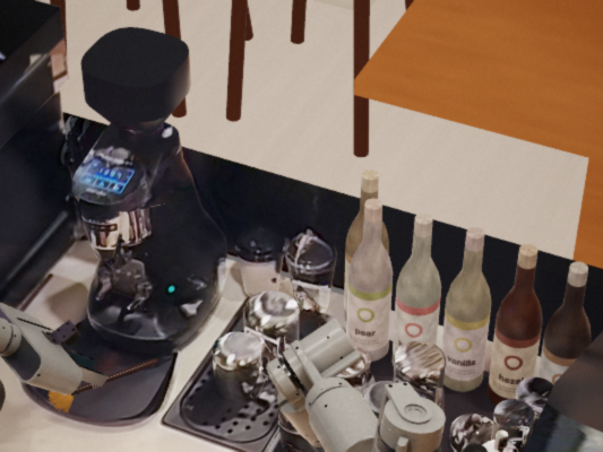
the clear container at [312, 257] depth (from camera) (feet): 7.9
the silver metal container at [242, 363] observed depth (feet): 7.5
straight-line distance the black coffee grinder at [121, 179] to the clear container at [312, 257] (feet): 1.2
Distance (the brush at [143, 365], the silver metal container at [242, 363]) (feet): 0.6
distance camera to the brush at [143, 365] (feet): 7.8
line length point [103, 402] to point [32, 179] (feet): 1.2
